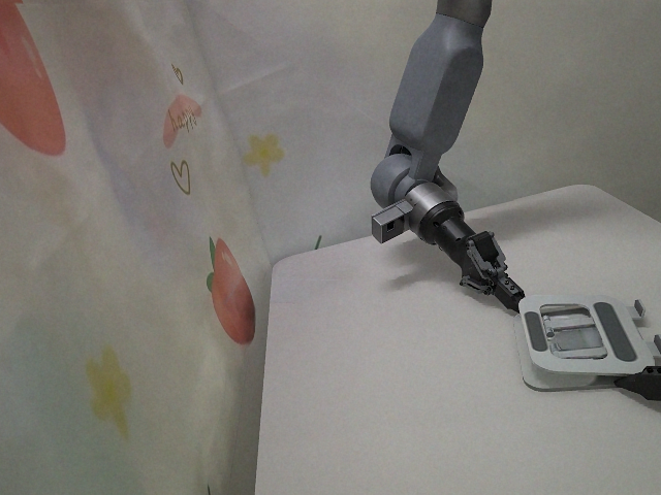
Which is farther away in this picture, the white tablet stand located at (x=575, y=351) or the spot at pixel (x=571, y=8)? The spot at pixel (x=571, y=8).
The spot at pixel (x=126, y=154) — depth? About 0.605 m.
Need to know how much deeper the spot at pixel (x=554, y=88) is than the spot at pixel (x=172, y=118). About 0.264 m.
